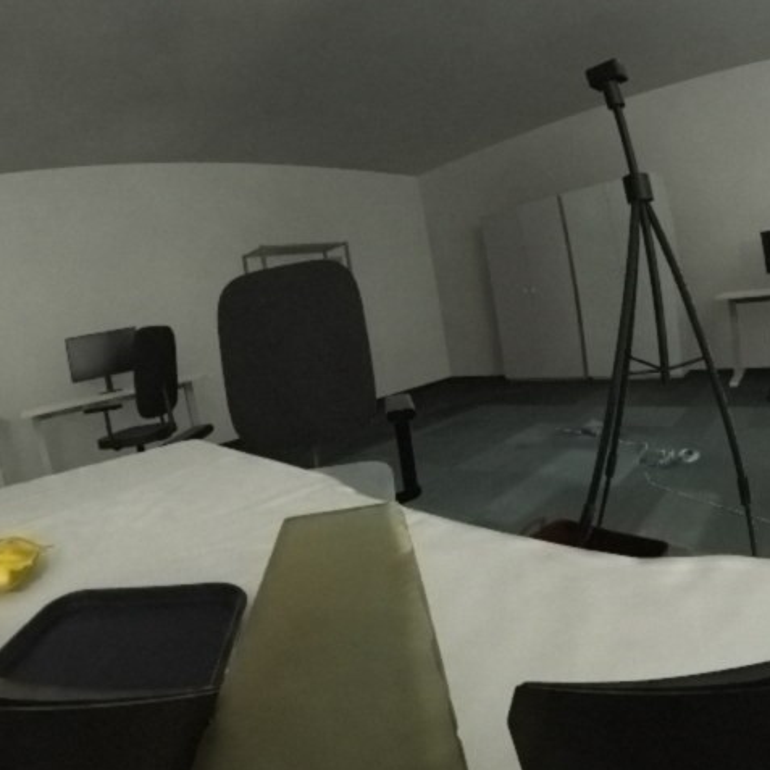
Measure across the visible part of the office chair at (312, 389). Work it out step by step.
True size ≈ 45.6 cm
Opposite edges: (227, 405), (374, 378)
Apparent size = sqrt((374 - 227)^2 + (405 - 378)^2) = 149 px
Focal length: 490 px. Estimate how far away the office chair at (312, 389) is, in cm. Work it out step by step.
Distance from the camera = focal length * true size / apparent size = 490 * 45.6 / 149 = 150.0 cm
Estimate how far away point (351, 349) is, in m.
1.433
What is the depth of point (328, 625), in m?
0.083
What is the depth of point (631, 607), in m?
0.203
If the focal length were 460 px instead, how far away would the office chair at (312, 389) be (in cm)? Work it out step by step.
Distance from the camera = focal length * true size / apparent size = 460 * 45.6 / 149 = 140.8 cm
